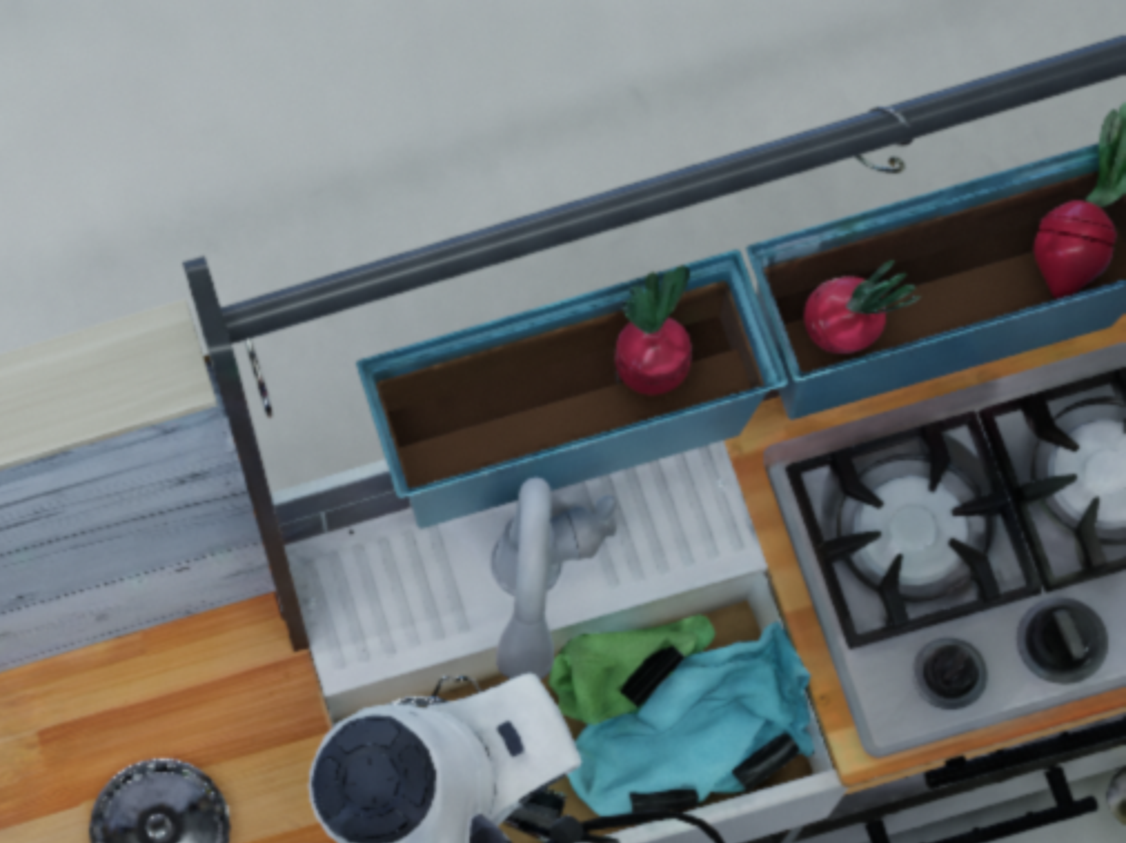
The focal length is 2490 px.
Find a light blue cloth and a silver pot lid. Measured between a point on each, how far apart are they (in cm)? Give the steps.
Light blue cloth: at (670, 741), depth ~ 178.5 cm
Silver pot lid: at (143, 819), depth ~ 173.8 cm
Gap in the image plane ~ 37.9 cm
Depth gap = 178.5 - 173.8 = 4.7 cm
Distance = sqrt(gap in the image plane**2 + depth gap**2) = sqrt(37.9**2 + 4.7**2) = 38.2 cm
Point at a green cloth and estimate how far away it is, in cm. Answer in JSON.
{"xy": [635, 659], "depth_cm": 175.8}
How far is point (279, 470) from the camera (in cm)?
239.9
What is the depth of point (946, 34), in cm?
245.1
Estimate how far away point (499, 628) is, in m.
1.757
